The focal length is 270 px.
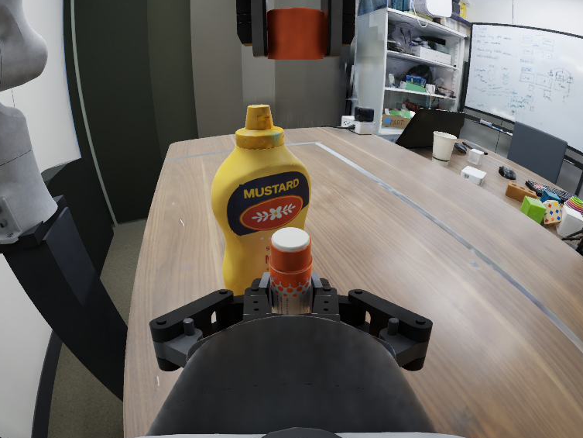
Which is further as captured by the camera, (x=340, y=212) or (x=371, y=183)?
(x=371, y=183)

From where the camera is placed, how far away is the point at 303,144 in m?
0.80

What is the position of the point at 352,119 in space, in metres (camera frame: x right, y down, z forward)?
(0.229, -0.371, 0.950)

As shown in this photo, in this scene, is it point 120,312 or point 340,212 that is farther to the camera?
point 120,312

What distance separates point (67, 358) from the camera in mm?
921

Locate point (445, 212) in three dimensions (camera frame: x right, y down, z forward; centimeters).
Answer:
(28.7, -1.3, 44.9)

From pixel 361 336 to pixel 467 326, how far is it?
25.5 cm

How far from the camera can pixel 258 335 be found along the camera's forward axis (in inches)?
2.36

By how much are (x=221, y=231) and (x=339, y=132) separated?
719 millimetres

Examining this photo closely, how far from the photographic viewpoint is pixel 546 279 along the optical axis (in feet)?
0.90

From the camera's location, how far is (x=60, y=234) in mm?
427

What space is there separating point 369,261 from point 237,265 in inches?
6.91

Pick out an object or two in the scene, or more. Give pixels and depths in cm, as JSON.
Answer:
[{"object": "white paper cup", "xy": [441, 156], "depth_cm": 82.0}, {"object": "white power strip box", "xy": [367, 125], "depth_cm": 91.9}, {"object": "glue stick", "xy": [294, 264], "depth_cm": 15.6}, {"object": "brown brick block", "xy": [517, 189], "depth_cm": 61.6}]

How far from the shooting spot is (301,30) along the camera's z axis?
0.319ft

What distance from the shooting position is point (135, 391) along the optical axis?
0.18m

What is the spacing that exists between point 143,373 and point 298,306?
0.16m

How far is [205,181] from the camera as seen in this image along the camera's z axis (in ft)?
1.84

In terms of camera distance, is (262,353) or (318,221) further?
(318,221)
